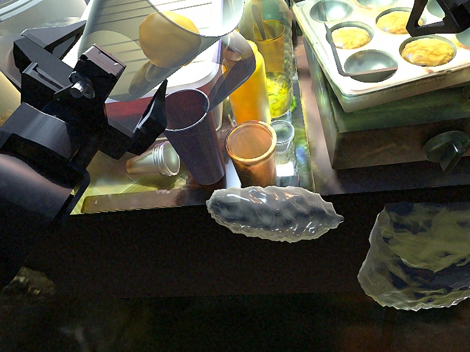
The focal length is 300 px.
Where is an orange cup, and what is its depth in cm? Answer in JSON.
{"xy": [257, 168], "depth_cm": 41.9}
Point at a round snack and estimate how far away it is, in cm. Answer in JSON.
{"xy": [433, 49], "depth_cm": 37.7}
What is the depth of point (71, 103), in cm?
25.5
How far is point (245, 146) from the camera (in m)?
0.469
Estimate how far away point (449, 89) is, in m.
0.402
